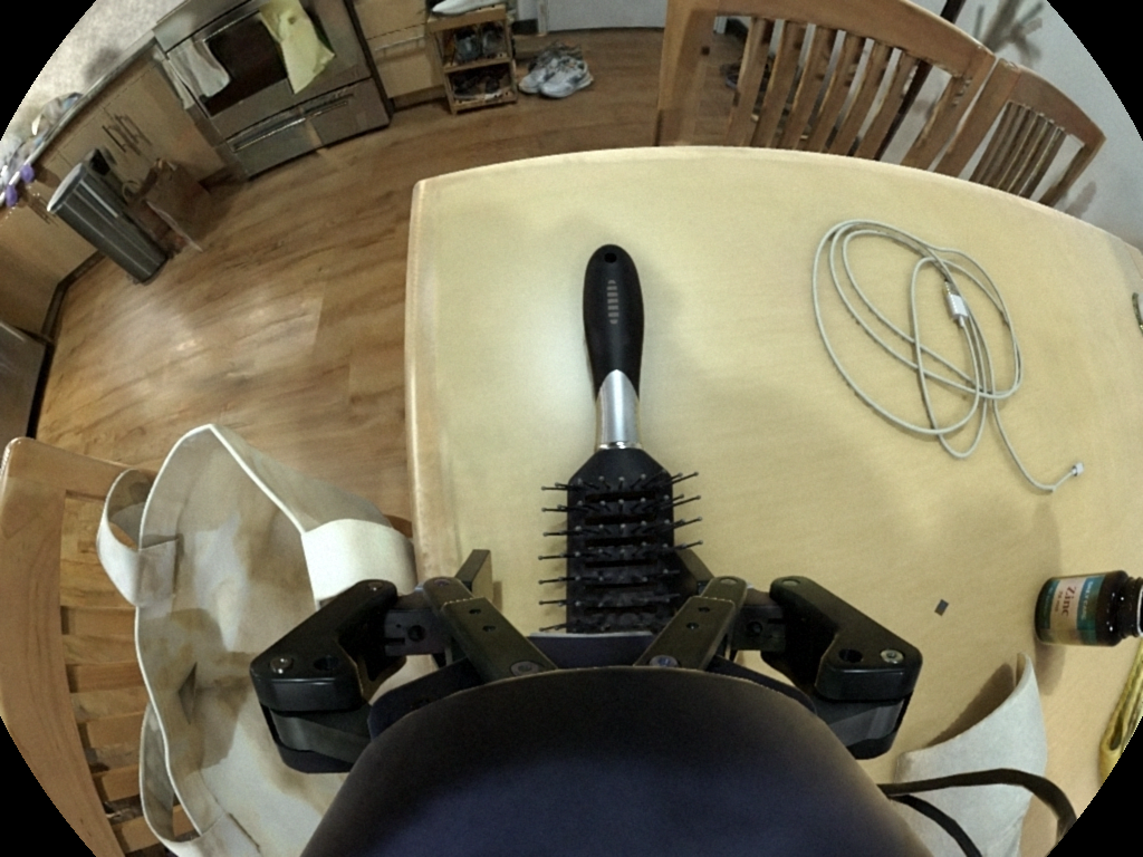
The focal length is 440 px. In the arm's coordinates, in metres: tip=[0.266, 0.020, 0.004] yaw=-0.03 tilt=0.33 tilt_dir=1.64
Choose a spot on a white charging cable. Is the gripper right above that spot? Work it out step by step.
White charging cable: at (959, 314)
Where the gripper would land: (583, 567)
Error right in the image ≈ 0.257 m
Error up in the image ≈ 0.139 m
Image right, in the arm's axes = (cos(yaw), sin(yaw)) = (cos(-0.03), sin(-0.03)) = (1.000, -0.030)
Image up, in the arm's axes = (-sin(yaw), cos(yaw)) = (0.030, 1.000)
Move = error right * image right + error up * image up = 0.257 * (1.000, -0.030) + 0.139 * (0.030, 1.000) = (0.261, 0.131) m
New position = tip + move = (0.266, 0.020) + (0.261, 0.131) = (0.527, 0.151) m
Length of the move = sqrt(0.261^2 + 0.131^2) = 0.292 m
Lined up (within 0.02 m)? 0.292 >= 0.02, so no
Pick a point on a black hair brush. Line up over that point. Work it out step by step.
Black hair brush: at (614, 385)
Where the gripper would land: (583, 567)
Error right in the image ≈ 0.014 m
Error up in the image ≈ 0.076 m
Image right, in the arm's axes = (cos(yaw), sin(yaw)) = (cos(-0.03), sin(-0.03)) = (1.000, -0.030)
Image up, in the arm's axes = (-sin(yaw), cos(yaw)) = (0.030, 1.000)
Move = error right * image right + error up * image up = 0.014 * (1.000, -0.030) + 0.076 * (0.030, 1.000) = (0.016, 0.076) m
New position = tip + move = (0.266, 0.020) + (0.016, 0.076) = (0.282, 0.096) m
Length of the move = sqrt(0.016^2 + 0.076^2) = 0.078 m
Lined up before moving (within 0.02 m)? 0.078 >= 0.02, so no
